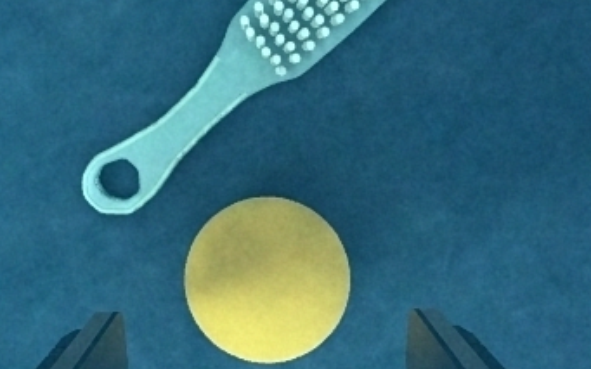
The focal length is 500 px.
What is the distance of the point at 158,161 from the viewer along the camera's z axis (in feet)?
0.696

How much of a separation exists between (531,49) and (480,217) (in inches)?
2.82

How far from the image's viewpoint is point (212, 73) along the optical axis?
0.208 meters

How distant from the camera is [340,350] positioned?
0.781 feet

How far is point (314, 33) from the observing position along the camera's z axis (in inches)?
8.23

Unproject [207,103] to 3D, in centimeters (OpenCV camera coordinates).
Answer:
(-3.8, -3.3, 21.0)

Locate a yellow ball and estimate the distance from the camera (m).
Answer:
(298, 278), 0.167 m

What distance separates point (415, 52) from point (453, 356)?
0.141 metres

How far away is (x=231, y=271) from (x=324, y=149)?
79mm

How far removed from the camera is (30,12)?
20.6 cm

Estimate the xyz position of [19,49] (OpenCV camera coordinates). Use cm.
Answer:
(-11.6, -5.6, 20.8)

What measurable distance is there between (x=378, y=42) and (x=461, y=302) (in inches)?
4.83

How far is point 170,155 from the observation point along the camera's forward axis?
8.35 inches

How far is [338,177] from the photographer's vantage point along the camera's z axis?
0.225 metres

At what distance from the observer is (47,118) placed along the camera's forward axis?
0.212m
